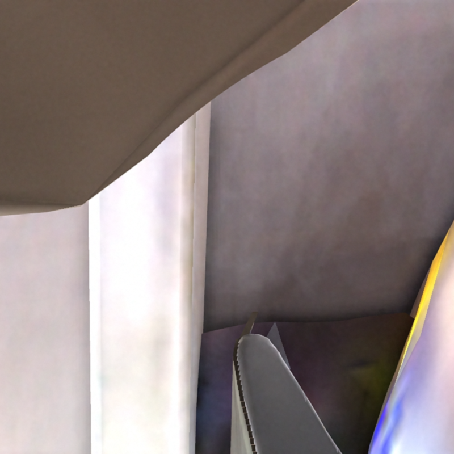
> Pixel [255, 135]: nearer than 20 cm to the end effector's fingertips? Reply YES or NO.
YES
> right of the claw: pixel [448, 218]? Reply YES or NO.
YES
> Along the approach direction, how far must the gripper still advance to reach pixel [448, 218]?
4.8 cm
